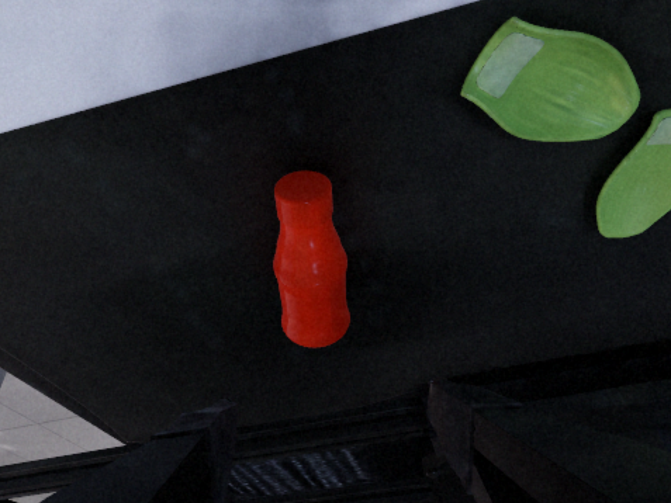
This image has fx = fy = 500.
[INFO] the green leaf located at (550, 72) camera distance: 16 cm
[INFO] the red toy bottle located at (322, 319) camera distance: 20 cm
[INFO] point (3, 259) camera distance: 21 cm
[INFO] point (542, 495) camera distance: 9 cm
